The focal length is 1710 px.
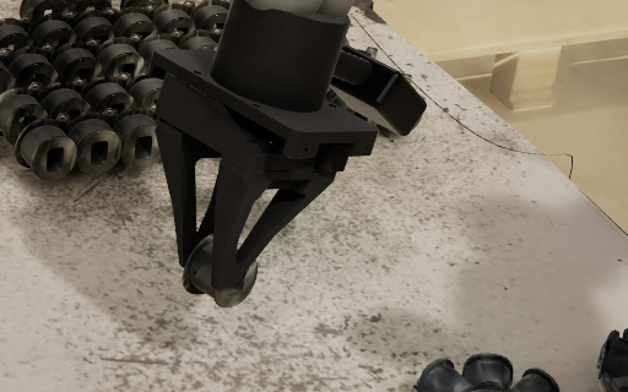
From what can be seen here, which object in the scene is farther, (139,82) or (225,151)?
(139,82)

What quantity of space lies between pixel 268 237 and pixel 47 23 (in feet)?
1.233

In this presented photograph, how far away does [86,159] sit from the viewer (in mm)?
1041

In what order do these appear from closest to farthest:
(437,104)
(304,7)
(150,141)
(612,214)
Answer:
(304,7) < (150,141) < (437,104) < (612,214)

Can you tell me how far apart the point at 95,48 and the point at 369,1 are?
0.287 meters

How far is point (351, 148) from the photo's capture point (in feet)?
2.659

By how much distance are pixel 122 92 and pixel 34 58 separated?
2.83 inches

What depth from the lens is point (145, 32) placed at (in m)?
1.183

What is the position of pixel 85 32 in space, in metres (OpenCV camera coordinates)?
(-0.155, -0.111, 1.160)

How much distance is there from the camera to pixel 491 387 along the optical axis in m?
0.878

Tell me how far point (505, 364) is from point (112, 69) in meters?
0.373

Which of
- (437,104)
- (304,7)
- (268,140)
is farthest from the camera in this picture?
(437,104)

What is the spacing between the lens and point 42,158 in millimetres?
1025

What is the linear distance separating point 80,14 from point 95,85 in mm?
124

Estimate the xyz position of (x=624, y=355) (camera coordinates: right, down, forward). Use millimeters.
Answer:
(166, 85, 912)

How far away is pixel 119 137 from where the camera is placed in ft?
3.449

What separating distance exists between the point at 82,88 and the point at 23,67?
0.045m

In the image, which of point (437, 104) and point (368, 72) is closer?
point (368, 72)

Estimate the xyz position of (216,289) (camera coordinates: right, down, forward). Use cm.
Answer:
(-4.8, 4.7, 84.8)

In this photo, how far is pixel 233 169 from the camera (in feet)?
2.608

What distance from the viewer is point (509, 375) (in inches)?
35.08

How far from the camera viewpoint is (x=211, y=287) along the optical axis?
33.43 inches

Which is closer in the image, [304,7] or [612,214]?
[304,7]
